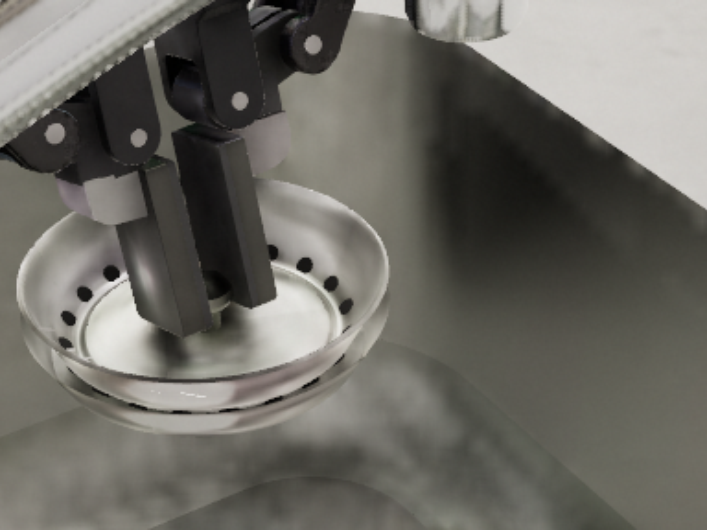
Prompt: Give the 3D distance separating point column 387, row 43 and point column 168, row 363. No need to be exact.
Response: Estimated: 15 cm.

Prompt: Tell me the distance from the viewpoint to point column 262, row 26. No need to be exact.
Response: 45 cm.

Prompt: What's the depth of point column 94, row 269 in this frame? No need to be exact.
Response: The depth is 48 cm.

